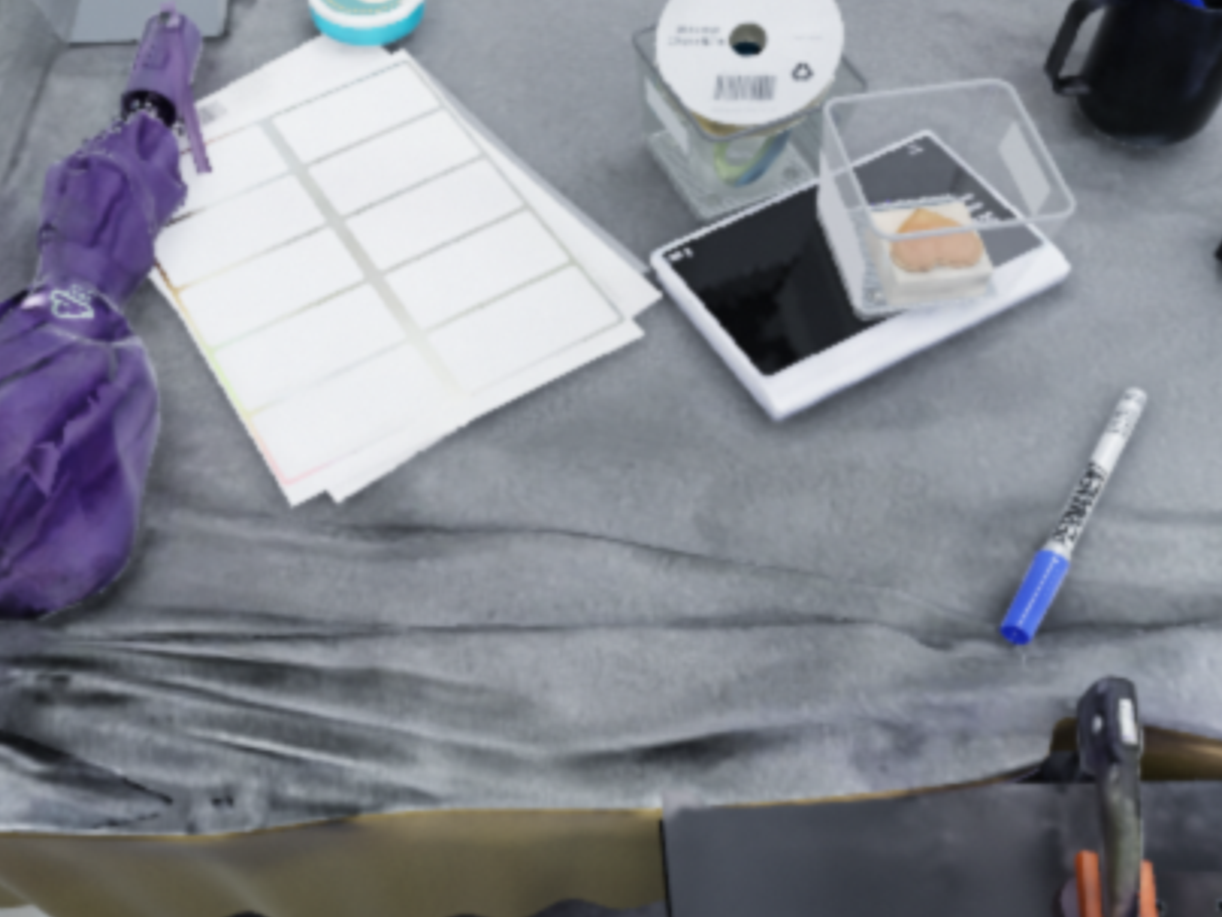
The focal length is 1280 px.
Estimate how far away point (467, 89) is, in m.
0.82
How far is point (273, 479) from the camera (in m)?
0.66
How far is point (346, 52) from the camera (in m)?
0.84
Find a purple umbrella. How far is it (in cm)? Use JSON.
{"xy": [16, 425], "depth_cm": 57.7}
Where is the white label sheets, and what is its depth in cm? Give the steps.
Pixel: (310, 252)
Edge pixels: (197, 343), (513, 184)
Size in the image = sqrt((513 - 197)^2 + (343 - 184)^2) = 354 px
Real size: about 21.0 cm
Distance from the camera = focal length * real size / size in the image = 1280 * 21.0 / 354 = 75.9 cm
